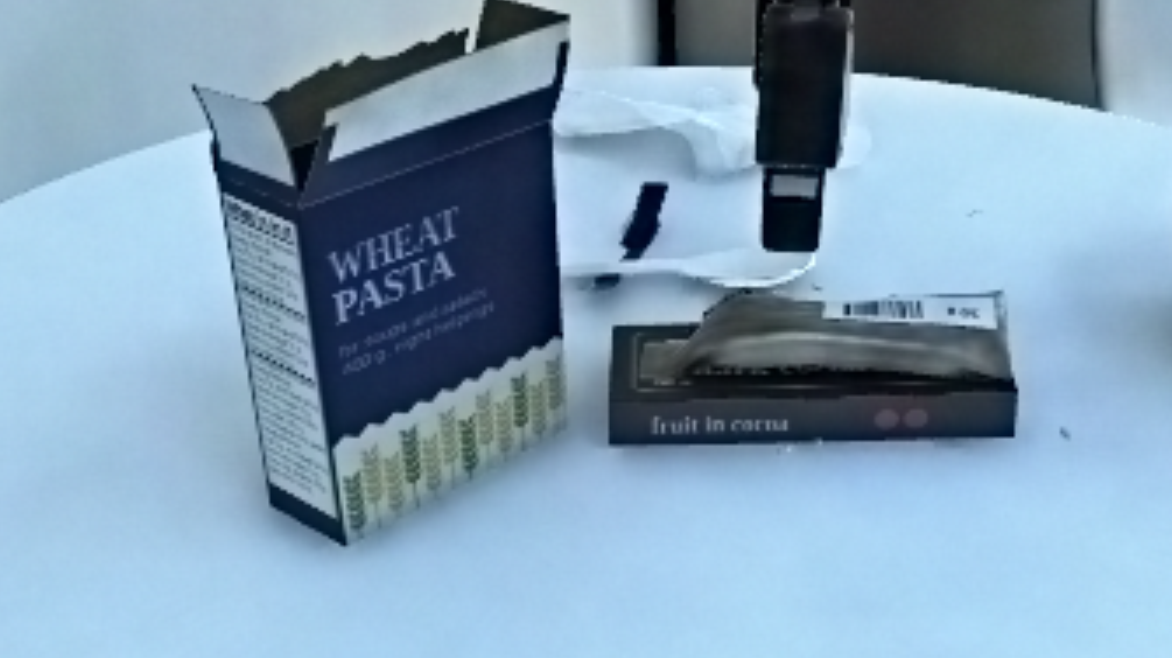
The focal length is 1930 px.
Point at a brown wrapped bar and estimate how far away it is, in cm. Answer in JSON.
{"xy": [771, 341], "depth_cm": 72.2}
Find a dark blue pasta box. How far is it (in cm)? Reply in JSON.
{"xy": [327, 250], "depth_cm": 62.3}
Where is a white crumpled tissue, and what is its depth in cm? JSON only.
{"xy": [715, 134], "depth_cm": 94.5}
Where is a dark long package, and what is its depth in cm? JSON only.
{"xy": [683, 407], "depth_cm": 71.9}
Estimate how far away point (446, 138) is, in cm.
64.0
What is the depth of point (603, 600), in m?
0.64
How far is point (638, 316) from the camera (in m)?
0.82
